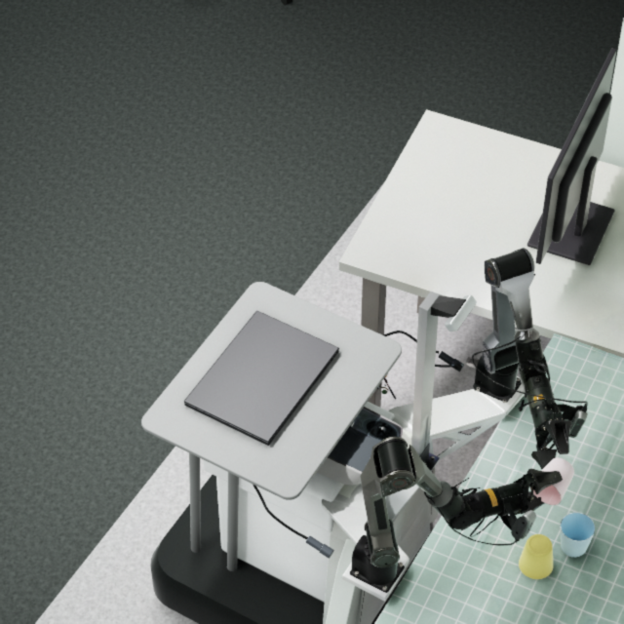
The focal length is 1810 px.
The blue cup at (570,533) — depth (meters)?
4.02
If I'm looking through this camera, how far away is the monitor at (572,207) (meters)?
4.45
Give me the depth of the yellow cup at (538,556). [meters]
3.91
Using depth, how far is the laptop at (282,365) from the pink cup at (566,472) (meters)?
0.74
How distant is the blue cup at (570,533) from the yellow cup at (538,556) (meters)?
0.15
Need the closer of the spot at (52,329) and the laptop at (282,365) to the camera.
laptop at (282,365)
Please determine how far apart the spot at (569,182) and the monitor at (572,207) are. [meters]
0.16
